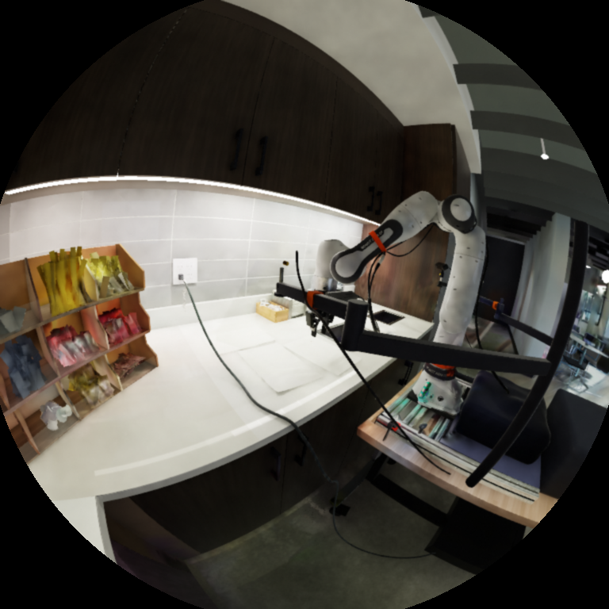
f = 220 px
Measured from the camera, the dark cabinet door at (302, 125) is 71.9 cm away.
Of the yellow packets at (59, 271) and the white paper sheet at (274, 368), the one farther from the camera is the white paper sheet.
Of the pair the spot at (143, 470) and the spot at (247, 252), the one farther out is the spot at (247, 252).
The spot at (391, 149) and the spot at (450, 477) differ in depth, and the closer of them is the spot at (450, 477).
